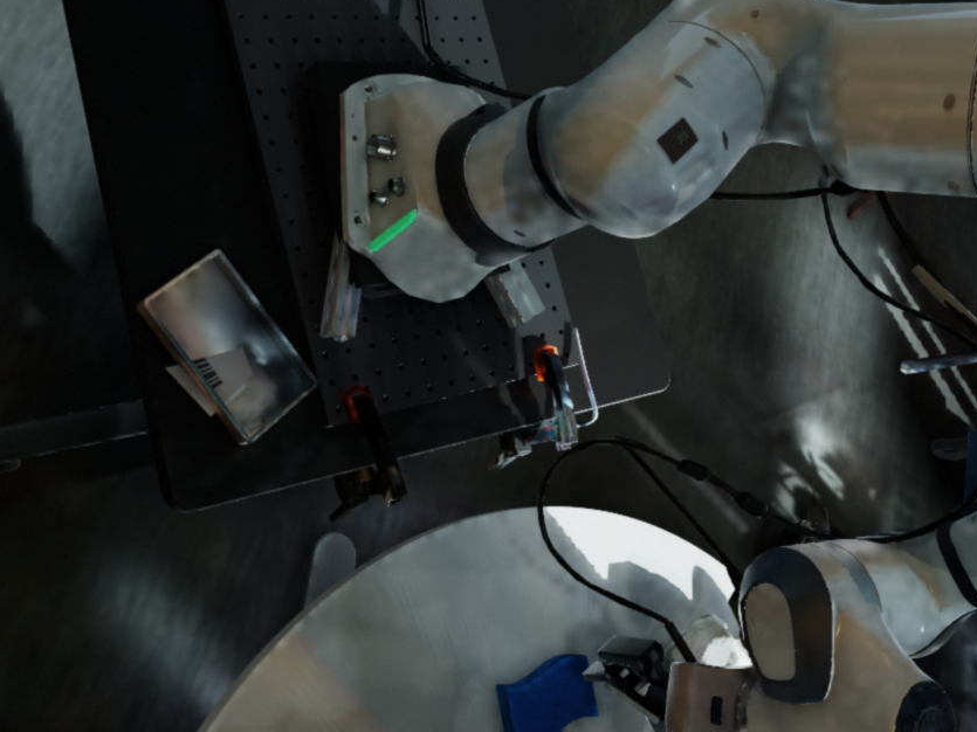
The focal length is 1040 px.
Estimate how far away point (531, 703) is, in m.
1.045
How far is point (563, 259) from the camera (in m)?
1.141
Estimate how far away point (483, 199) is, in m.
0.830
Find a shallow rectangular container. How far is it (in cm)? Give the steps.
Pixel: (233, 375)
Edges: (171, 279), (275, 420)
Size in pixels = sqrt((275 - 171)**2 + (420 - 279)**2) = 175 px
Real size ~ 15.0 cm
Distance from the camera = focal length * real size / size in pixels = 1040 * 15.0 / 175 = 89.1 cm
